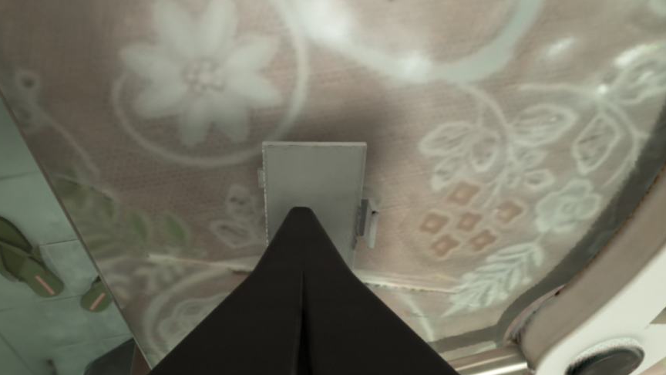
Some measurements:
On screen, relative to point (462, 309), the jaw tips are higher.
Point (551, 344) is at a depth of 5 in.
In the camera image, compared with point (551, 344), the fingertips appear higher.
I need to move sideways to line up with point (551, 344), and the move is 3 in to the right.
